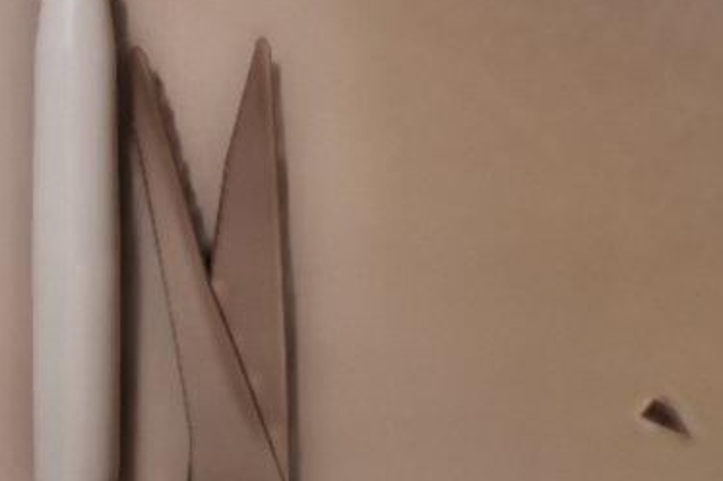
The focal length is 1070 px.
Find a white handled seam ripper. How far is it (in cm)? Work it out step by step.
Pixel: (59, 361)
Endpoints: (32, 152), (117, 152)
Apparent span = 117 − 32 = 85 px
Real span ≈ 1.0 cm
Distance = focal length × real span / apparent span = 1070 × 1.0 / 85 = 12.6 cm
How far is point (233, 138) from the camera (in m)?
0.13
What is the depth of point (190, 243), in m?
0.13
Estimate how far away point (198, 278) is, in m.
0.13
